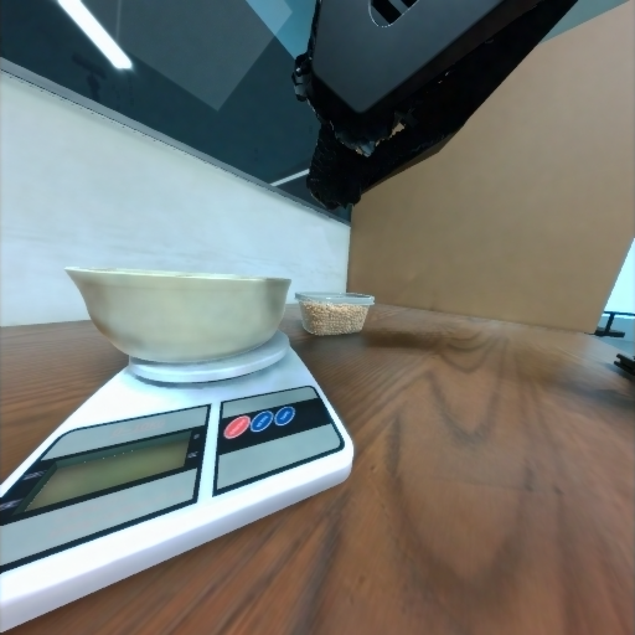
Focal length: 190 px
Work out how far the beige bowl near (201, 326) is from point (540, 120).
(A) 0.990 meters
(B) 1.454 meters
A
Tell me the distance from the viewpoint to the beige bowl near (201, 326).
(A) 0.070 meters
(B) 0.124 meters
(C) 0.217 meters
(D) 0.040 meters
B
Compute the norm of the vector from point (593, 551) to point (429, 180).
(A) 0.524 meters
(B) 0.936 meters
B
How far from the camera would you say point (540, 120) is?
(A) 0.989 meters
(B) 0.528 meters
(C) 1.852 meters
B
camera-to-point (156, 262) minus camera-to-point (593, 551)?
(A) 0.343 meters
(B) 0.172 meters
A
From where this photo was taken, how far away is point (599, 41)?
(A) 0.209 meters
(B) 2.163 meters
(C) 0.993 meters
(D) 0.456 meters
D
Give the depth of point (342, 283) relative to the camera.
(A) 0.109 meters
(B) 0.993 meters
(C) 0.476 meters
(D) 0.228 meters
B
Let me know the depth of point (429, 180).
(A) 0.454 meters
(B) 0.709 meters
B
